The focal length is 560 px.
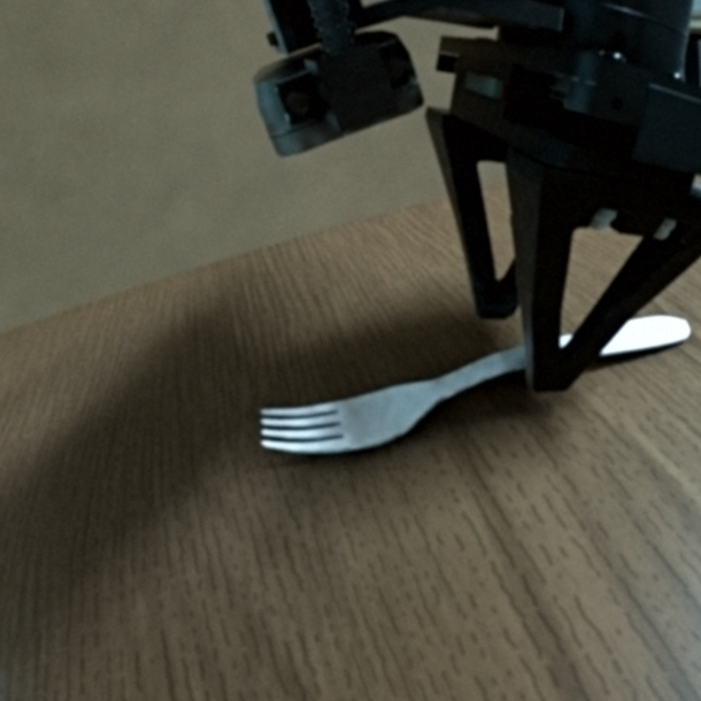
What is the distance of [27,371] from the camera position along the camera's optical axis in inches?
11.10

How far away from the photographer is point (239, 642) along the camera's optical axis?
0.13 meters

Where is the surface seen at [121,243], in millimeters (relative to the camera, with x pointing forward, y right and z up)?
(333, -147, 67)

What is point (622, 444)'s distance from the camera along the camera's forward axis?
0.16m

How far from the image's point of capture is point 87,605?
0.477ft

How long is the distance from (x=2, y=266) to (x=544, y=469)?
1.116 ft

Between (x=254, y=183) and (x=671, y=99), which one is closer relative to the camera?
(x=671, y=99)

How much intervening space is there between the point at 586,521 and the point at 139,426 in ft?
0.56

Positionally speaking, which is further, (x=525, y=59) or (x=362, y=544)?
(x=362, y=544)

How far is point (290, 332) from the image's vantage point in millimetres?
258

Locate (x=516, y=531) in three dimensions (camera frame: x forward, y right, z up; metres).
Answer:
(0.142, 0.044, -0.049)

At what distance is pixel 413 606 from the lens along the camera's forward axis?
5.12 inches

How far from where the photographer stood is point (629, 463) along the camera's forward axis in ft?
0.49

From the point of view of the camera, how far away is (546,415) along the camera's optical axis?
0.578 feet

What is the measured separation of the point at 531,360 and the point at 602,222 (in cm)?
5.0

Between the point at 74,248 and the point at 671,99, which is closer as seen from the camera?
the point at 671,99
